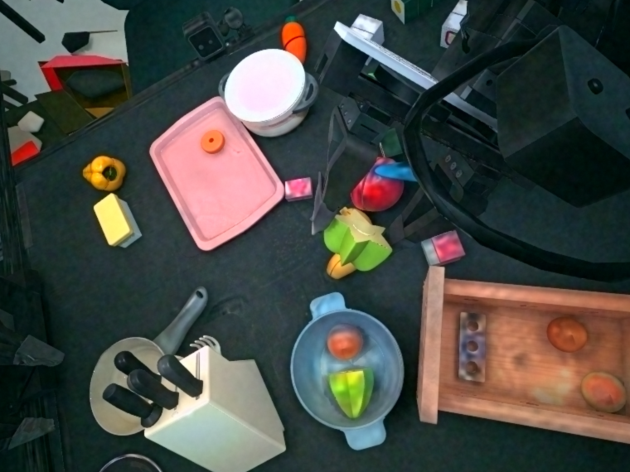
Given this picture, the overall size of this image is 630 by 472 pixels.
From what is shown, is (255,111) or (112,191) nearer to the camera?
(255,111)

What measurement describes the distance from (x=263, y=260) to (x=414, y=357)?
226mm

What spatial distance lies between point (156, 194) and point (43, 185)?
0.23 meters

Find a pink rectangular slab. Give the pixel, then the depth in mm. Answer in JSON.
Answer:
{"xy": [245, 190], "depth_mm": 535}

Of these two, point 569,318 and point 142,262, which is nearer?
point 569,318

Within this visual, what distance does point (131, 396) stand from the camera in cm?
32.3

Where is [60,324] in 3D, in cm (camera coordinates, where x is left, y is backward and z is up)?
(38.1, -55.5, -13.2)

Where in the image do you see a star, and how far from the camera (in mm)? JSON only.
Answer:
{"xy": [373, 247], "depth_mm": 254}

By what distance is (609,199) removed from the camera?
0.42 meters

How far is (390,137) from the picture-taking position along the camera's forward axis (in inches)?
18.26

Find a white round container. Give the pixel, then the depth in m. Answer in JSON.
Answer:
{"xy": [256, 98], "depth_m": 0.515}

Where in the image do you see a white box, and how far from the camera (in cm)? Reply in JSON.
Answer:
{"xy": [242, 427], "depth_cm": 36.4}

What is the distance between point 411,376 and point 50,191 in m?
0.64

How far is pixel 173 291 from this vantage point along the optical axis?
1.715ft

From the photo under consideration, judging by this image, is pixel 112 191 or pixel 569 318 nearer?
pixel 569 318

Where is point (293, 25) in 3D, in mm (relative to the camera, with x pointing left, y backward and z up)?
(31, -554, 314)

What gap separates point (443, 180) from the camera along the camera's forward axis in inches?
10.30

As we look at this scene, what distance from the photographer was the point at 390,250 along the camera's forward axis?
25.5 centimetres

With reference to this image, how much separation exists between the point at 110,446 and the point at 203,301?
22.8 centimetres

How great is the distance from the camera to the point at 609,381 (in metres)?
0.35

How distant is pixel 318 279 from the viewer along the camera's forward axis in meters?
0.48
